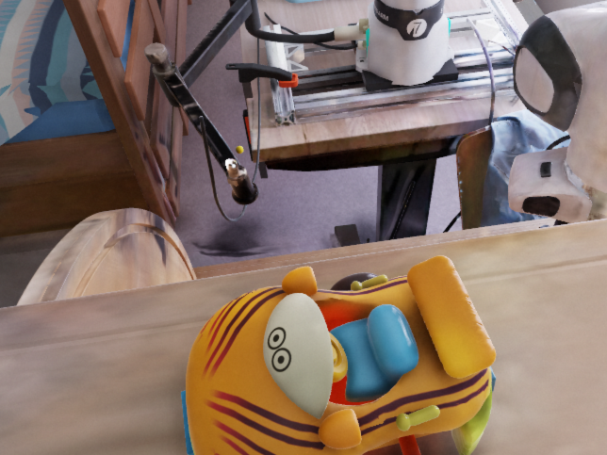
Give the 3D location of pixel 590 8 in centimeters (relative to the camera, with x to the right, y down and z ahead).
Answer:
(24.4, -18.6, 48.8)

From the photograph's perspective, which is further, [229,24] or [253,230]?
[253,230]

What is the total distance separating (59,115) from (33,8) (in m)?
0.386

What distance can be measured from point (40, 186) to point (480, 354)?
1745 millimetres

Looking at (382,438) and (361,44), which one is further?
(361,44)

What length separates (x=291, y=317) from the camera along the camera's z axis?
206mm

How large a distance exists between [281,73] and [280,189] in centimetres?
93.1

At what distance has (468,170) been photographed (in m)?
0.966

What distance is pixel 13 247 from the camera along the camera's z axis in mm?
1907

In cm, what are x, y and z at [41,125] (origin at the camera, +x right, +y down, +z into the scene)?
(-67.6, -26.2, 151.4)

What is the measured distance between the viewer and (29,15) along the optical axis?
162.1 cm

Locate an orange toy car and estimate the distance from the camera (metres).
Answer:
(379, 382), 0.212 metres

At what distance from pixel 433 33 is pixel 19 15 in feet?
3.983

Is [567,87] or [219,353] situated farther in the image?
[567,87]

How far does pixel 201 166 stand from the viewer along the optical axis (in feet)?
6.850

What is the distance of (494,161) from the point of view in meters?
0.901

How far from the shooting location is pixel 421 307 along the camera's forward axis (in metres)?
0.214

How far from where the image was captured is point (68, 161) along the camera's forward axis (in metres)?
1.602
